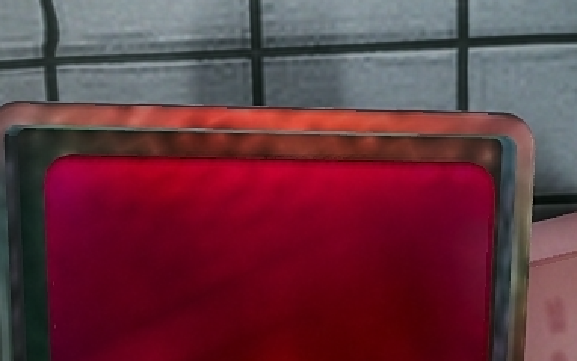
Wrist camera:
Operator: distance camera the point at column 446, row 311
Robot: 11.2 cm.
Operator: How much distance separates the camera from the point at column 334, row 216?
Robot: 11.0 cm.
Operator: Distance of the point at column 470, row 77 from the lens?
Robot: 17.0 cm.
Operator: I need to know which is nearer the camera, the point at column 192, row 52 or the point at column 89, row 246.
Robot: The point at column 89, row 246.
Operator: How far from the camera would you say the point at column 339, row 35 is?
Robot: 16.7 cm.
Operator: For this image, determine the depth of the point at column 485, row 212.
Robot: 11.1 cm.
